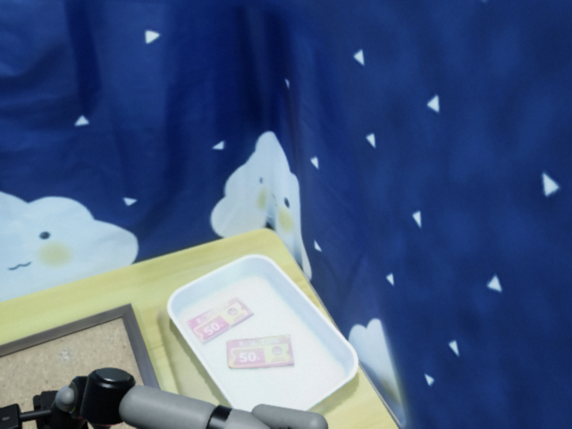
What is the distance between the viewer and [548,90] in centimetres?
51.9

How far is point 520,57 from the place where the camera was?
0.538 metres

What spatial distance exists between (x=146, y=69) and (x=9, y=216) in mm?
402

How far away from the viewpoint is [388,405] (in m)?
1.019

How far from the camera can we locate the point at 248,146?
118.9 cm

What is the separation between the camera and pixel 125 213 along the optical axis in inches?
46.05

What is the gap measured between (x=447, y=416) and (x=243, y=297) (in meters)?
0.498

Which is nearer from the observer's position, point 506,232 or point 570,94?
point 570,94

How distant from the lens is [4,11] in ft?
2.700

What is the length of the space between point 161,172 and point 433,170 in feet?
2.053

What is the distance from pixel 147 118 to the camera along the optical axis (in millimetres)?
1042

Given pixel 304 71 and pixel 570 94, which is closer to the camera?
pixel 570 94

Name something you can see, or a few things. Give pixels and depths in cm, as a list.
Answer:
- white tray (329,374): 105.0 cm
- pink coupon (248,349): 107.5 cm

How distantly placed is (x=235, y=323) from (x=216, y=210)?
0.286 m

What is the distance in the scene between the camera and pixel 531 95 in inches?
21.20

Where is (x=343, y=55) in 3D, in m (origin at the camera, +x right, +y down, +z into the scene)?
(0.089, -0.246, 0.835)

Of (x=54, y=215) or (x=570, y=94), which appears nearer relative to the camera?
(x=570, y=94)

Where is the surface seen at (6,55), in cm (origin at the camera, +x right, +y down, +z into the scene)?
(-45.0, -25.5, 86.9)
